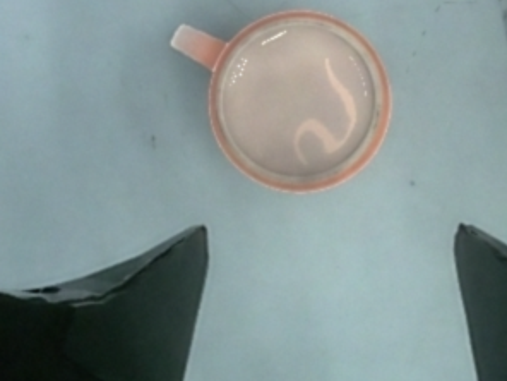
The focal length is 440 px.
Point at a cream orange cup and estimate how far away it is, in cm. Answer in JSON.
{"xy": [309, 93], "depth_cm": 18.9}
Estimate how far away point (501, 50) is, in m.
0.272
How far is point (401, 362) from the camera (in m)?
0.288
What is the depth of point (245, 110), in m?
0.189
